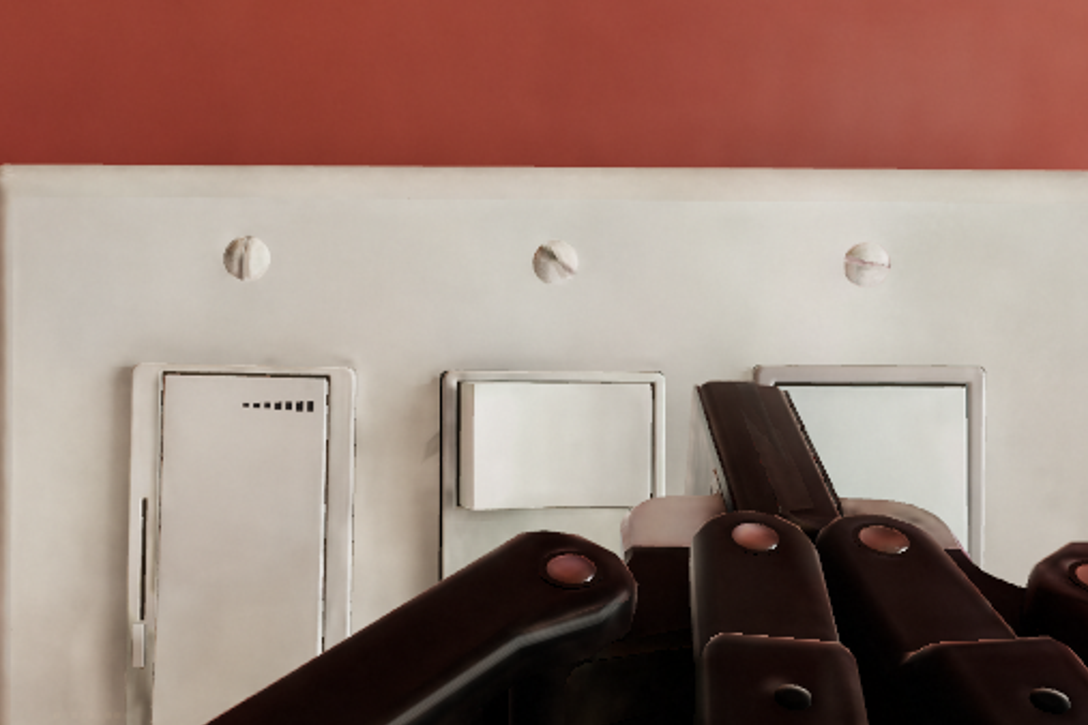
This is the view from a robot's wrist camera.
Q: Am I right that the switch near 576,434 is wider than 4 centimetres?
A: no
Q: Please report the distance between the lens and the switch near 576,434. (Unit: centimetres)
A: 19.4 centimetres
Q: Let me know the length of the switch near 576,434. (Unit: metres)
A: 0.028 metres
